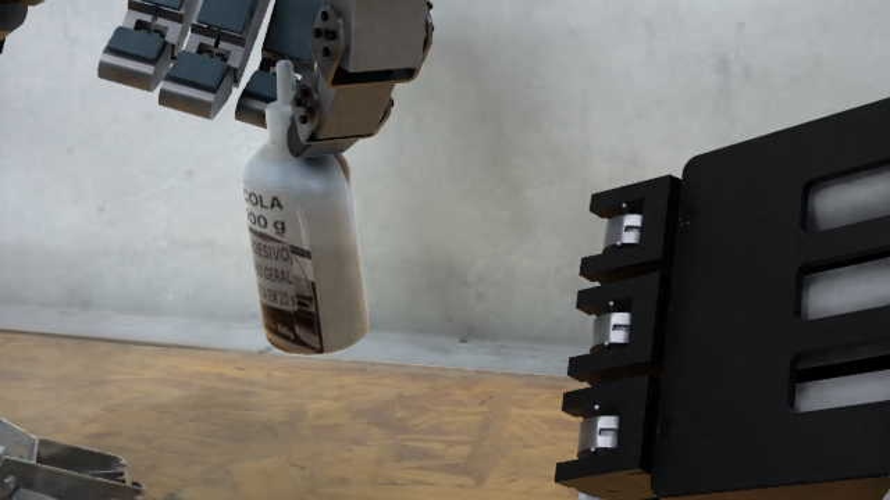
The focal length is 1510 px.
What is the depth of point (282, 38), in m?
0.703
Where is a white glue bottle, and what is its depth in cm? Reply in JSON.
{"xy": [280, 196], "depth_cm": 66.2}
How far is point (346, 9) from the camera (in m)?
0.581
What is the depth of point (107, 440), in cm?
73.6
